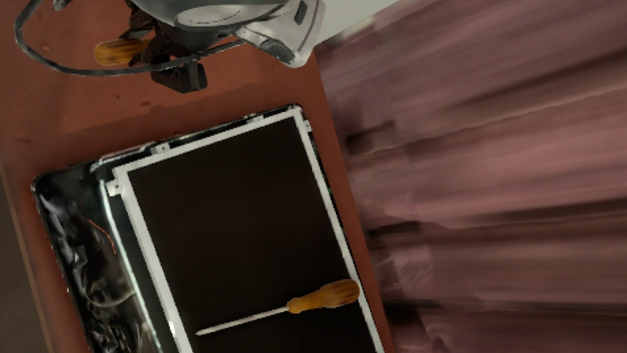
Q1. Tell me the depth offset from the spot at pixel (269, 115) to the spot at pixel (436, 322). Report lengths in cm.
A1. by 16.7 cm

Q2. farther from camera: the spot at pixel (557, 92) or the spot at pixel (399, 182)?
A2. The spot at pixel (399, 182) lies farther out.

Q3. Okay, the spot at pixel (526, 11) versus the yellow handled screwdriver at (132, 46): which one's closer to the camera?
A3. The yellow handled screwdriver at (132, 46) is closer to the camera.

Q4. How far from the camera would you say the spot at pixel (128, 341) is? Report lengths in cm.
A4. Close to 70.8 cm.

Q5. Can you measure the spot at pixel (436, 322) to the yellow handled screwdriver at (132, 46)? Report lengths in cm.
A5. Somewhere around 60.6 cm.

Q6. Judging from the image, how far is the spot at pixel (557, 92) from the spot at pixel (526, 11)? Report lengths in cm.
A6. About 10.0 cm apart.

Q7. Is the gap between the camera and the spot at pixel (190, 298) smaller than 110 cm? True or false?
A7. True.

